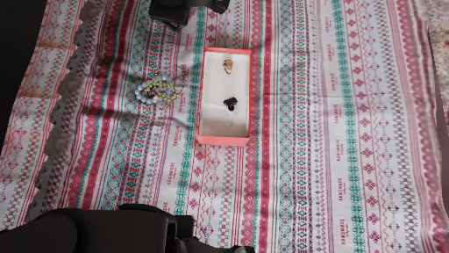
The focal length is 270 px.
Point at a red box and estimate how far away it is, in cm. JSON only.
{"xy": [222, 131], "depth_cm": 51.5}
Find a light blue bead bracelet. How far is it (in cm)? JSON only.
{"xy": [143, 85], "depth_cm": 56.0}
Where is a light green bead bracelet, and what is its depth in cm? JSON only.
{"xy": [175, 87], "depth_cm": 56.7}
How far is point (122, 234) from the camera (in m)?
0.229
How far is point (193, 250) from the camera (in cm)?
31.4
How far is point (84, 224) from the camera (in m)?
0.230
